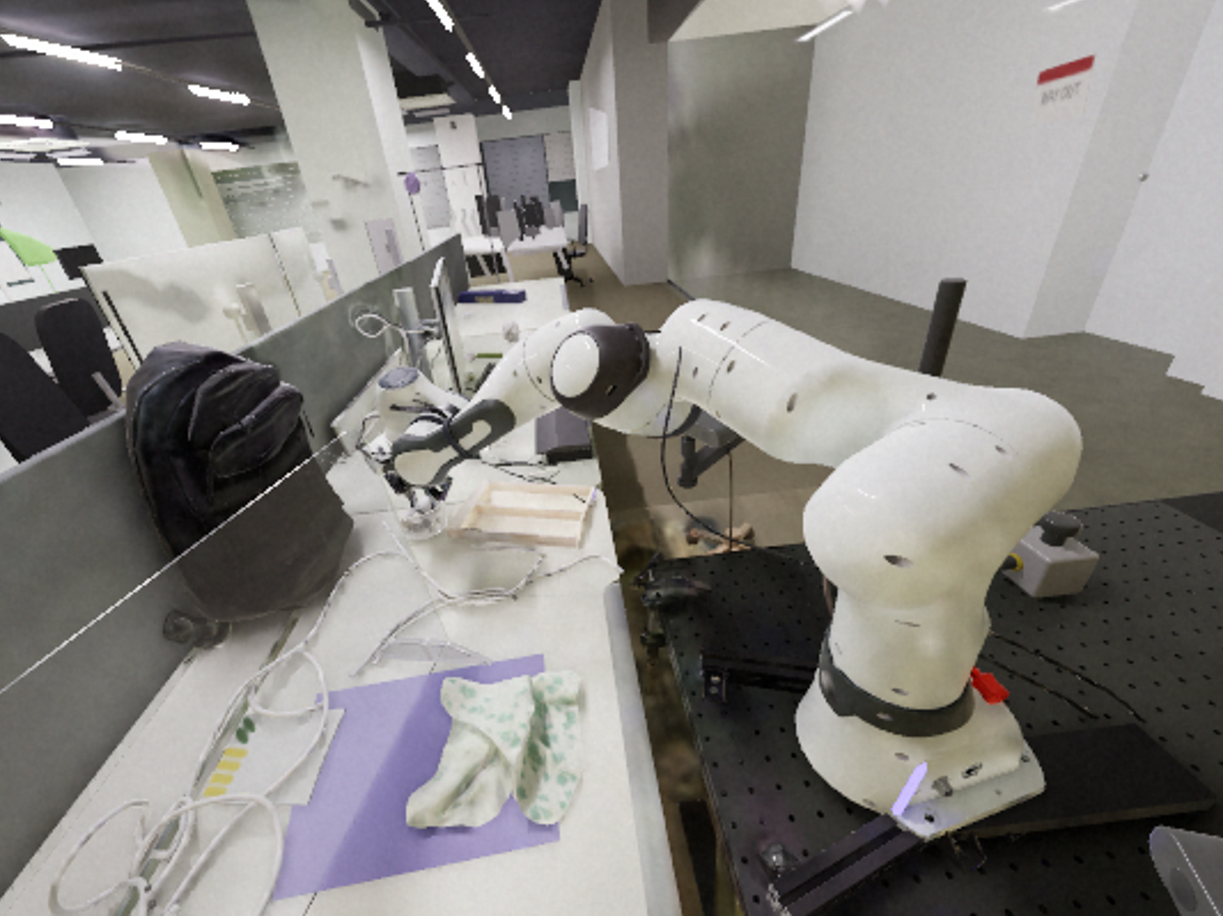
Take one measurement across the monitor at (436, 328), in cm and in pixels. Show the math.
Real size ≈ 18.3 cm
Endpoints: (404, 336), (458, 324)
Apparent size = sqrt((458 - 404)^2 + (336 - 324)^2) = 55 px
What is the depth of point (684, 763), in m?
1.303
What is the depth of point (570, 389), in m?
0.523
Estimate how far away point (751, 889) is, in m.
0.461
